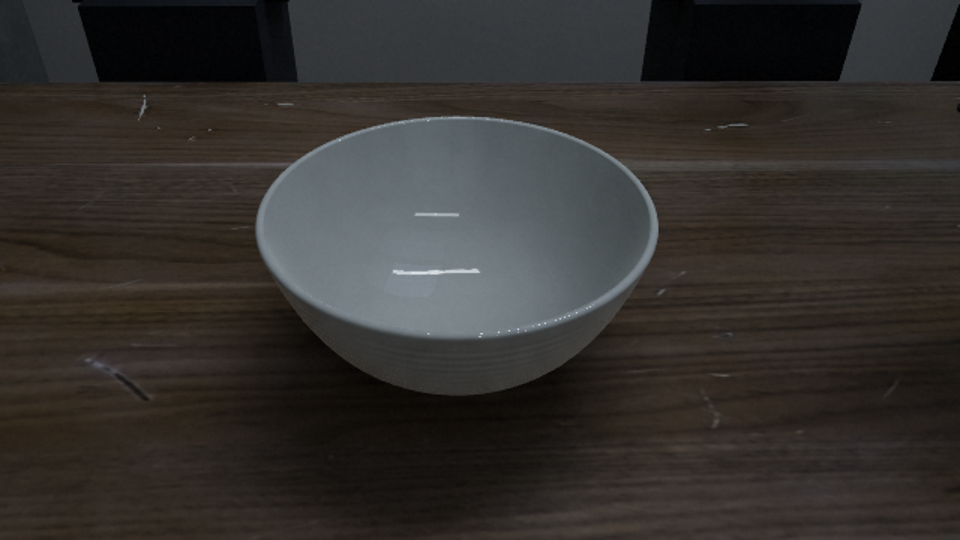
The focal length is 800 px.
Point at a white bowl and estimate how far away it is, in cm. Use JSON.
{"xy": [476, 282], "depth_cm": 33.8}
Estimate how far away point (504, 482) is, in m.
0.270
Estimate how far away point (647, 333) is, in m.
0.331
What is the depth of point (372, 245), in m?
0.335
